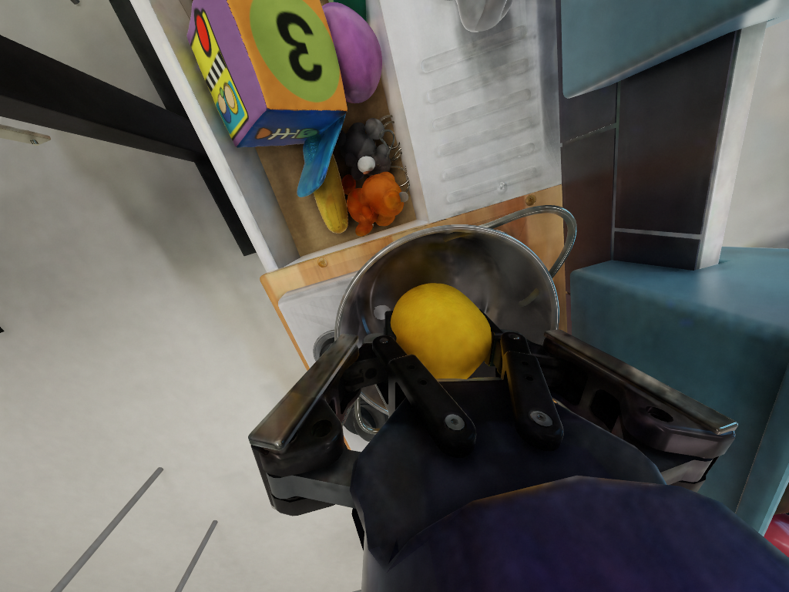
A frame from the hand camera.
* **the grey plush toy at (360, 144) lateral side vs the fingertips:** Left.
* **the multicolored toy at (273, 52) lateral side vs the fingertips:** Left.
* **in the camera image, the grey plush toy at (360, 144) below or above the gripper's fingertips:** Above.
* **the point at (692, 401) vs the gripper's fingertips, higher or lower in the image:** Lower.
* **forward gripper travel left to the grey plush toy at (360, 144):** 131 millimetres.
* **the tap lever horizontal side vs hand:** Right.
